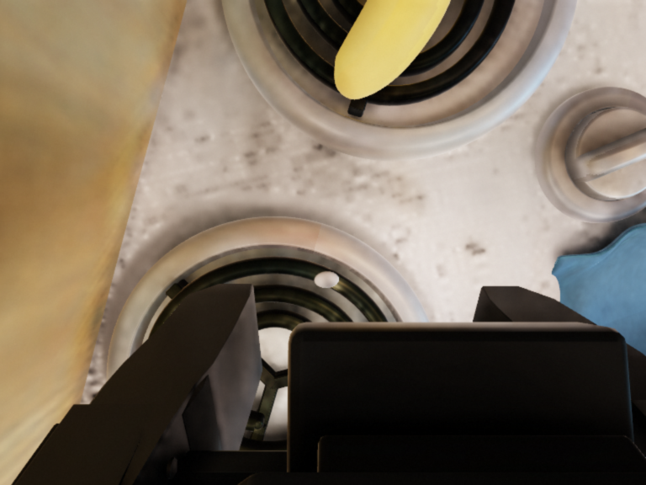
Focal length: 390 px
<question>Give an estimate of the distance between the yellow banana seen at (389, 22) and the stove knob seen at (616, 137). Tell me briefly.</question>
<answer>About 102 millimetres.</answer>
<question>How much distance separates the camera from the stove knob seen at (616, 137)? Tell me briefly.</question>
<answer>147 millimetres.</answer>
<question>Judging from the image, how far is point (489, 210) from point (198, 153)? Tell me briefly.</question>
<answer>Close to 122 millimetres.</answer>
